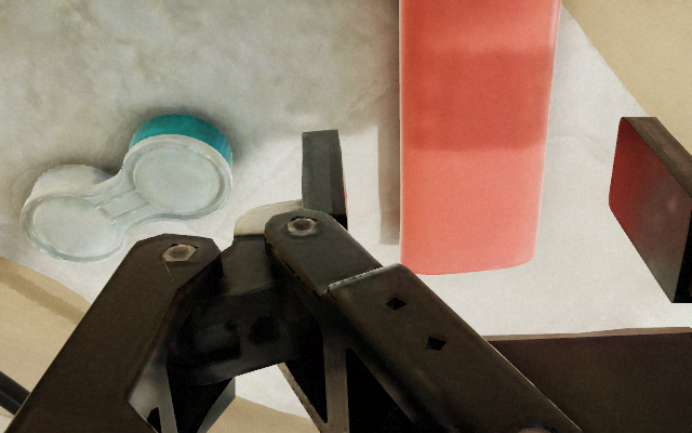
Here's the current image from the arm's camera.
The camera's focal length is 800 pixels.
The vertical component of pixel [382, 161]'s offset from the gripper axis, in the wrist image, is 3 centimetres down.
With the gripper as reference, the red case at pixel [491, 143] sits to the right.
The off-center distance of pixel [140, 100] from the gripper centerline is 8 centimetres to the left.
To center on pixel [228, 149], the arm must translate left.
